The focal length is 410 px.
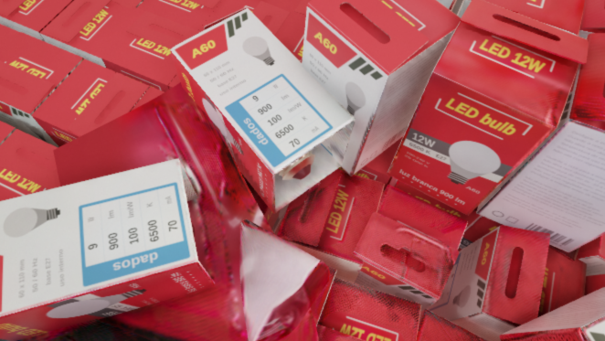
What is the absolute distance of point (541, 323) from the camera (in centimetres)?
21.3

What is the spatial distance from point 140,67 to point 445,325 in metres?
0.277

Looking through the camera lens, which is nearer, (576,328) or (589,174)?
(576,328)

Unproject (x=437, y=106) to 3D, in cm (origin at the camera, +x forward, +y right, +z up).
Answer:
(20.7, 6.7, 3.2)

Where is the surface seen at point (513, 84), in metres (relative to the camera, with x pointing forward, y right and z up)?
(0.188, 0.096, 0.039)

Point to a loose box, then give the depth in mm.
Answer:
(0, 253), 190 mm

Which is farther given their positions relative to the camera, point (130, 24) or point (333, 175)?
point (130, 24)

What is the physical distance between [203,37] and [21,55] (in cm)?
16.3

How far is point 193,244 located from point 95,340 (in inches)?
3.23

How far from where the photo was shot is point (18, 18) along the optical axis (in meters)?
0.330

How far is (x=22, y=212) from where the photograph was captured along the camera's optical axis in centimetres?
20.0

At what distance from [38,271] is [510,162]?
0.232 meters

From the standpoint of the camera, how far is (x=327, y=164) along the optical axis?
0.927 ft

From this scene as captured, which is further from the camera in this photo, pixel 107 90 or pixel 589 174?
pixel 107 90

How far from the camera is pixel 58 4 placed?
1.115ft

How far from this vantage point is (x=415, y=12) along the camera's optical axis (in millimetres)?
209

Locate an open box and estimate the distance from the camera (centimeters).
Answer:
(237,81), 24.0 centimeters

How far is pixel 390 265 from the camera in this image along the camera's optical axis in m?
0.253

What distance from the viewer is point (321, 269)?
0.236m
